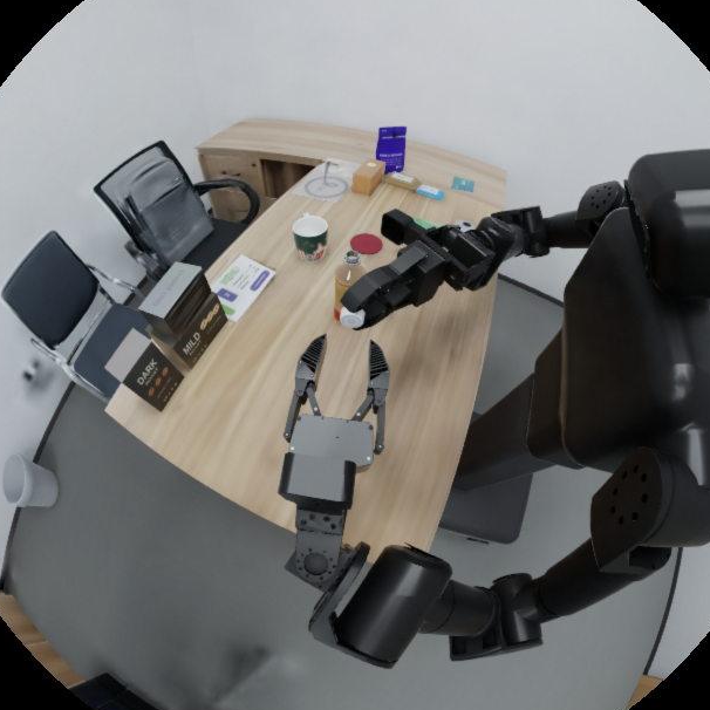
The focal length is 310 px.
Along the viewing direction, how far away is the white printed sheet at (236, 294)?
About 72.6cm from the camera.

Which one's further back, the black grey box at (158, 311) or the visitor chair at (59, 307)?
I think the visitor chair.

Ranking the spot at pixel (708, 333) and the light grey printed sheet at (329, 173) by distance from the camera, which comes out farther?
The light grey printed sheet at (329, 173) sits farther back.

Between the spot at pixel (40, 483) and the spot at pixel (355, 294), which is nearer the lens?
The spot at pixel (355, 294).

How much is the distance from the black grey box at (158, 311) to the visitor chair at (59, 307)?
Around 105.7cm, point to point.

